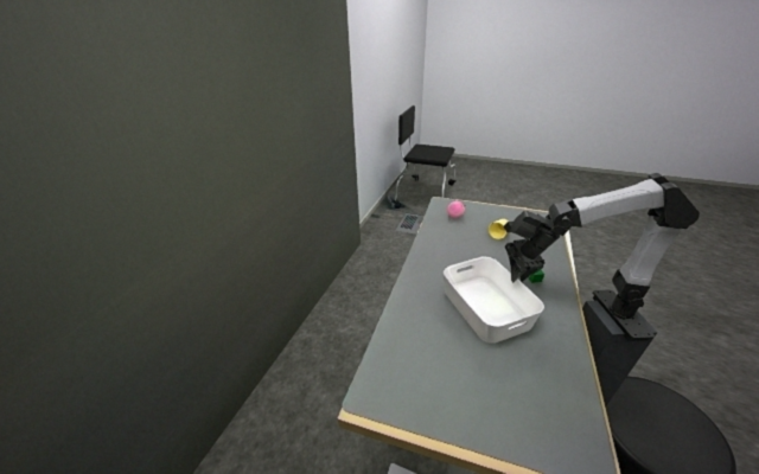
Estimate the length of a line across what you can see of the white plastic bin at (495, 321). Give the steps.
Real size ≈ 29.8 cm
Edges: (455, 264), (524, 332)
Size in pixels = √((524 - 455)² + (332 - 264)²) = 97 px
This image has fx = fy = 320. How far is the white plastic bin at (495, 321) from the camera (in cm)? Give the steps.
Distance from the camera = focal length · real size / size in pixels = 320 · 29.8 / 97 = 98.3 cm
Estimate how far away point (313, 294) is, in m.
2.09
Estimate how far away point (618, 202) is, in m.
0.82
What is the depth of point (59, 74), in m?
0.72
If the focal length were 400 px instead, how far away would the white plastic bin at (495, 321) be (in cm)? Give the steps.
Distance from the camera = focal length · real size / size in pixels = 400 · 29.8 / 97 = 122.9 cm
